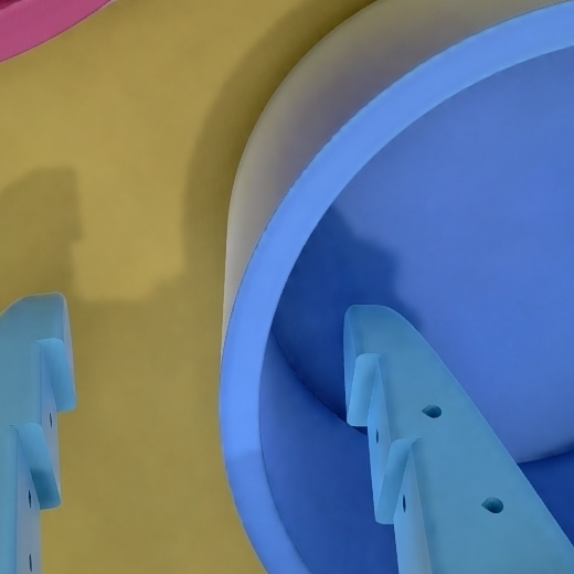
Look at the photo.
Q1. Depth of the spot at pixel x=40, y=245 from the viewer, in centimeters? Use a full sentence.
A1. The spot at pixel x=40, y=245 appears at a camera distance of 14.8 centimeters.

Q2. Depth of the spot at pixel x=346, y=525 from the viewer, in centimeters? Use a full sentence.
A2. The spot at pixel x=346, y=525 lies at roughly 12.5 centimeters from the camera.

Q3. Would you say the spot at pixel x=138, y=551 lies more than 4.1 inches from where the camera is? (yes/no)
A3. Yes

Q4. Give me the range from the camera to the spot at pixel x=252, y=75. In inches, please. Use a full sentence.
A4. The spot at pixel x=252, y=75 sits 5.5 inches from the camera.

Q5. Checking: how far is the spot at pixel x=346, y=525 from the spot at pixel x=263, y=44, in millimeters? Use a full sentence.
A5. As the crow flies, the spot at pixel x=346, y=525 to the spot at pixel x=263, y=44 is 67 millimeters.

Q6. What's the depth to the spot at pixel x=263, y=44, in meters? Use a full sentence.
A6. The spot at pixel x=263, y=44 sits 0.139 meters from the camera.

